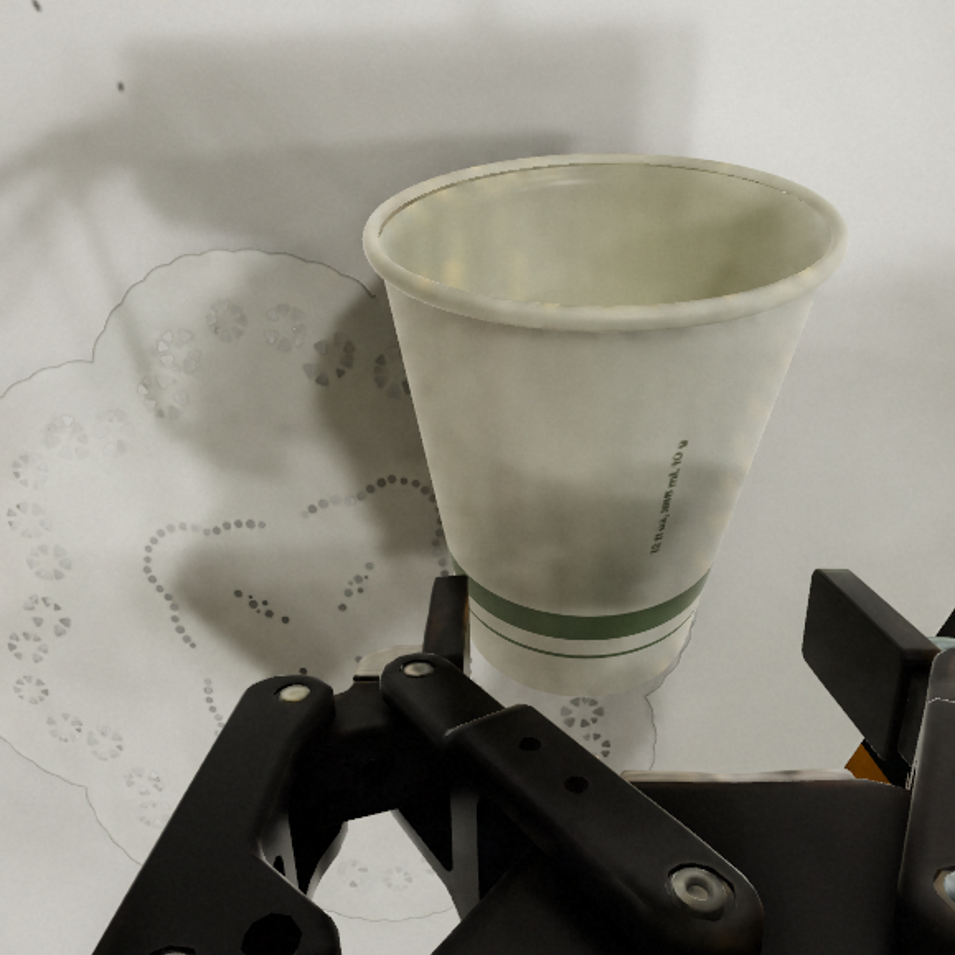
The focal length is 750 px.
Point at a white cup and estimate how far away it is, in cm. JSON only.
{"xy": [556, 484], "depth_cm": 13.9}
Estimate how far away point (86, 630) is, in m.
0.26
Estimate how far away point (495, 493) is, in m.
0.15
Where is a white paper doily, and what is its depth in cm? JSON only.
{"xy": [238, 393], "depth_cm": 22.7}
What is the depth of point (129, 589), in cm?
25.0
